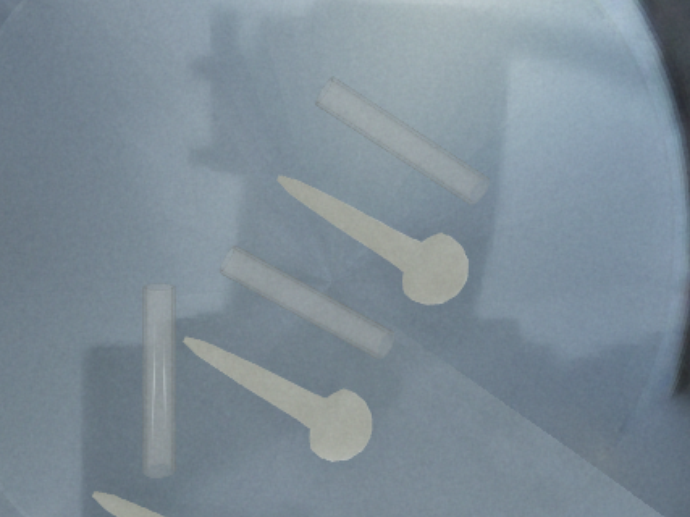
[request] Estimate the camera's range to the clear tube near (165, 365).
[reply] 142 mm
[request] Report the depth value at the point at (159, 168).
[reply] 140 mm
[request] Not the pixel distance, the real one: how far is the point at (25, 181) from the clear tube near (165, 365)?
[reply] 46 mm
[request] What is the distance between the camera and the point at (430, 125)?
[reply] 154 mm
